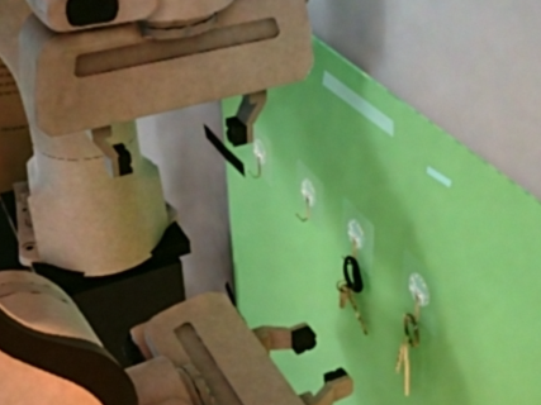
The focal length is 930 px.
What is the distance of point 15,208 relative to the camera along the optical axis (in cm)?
113.2

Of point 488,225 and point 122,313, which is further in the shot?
point 122,313

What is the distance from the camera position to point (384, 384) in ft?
2.674

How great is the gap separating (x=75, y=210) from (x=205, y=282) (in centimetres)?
32.3

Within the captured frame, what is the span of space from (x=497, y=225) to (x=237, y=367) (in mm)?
221

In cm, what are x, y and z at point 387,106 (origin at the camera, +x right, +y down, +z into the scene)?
(8.6, -7.0, 67.8)

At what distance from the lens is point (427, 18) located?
60.3cm

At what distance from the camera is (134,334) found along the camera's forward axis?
0.738 meters

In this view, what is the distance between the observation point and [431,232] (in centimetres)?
66.7

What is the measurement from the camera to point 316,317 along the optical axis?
0.923 metres

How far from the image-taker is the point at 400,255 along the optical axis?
2.363ft

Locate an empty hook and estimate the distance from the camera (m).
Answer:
(311,195), 0.847 m

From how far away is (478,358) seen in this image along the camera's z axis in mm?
654

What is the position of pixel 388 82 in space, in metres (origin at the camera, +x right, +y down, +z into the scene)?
(0.086, -0.087, 0.673)

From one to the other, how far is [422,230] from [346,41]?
0.523 ft

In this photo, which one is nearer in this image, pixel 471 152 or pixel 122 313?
pixel 471 152

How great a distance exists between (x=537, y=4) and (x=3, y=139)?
112.2cm

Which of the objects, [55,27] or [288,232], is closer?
[55,27]

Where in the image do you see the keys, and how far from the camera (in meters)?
(356,277), 0.784 meters
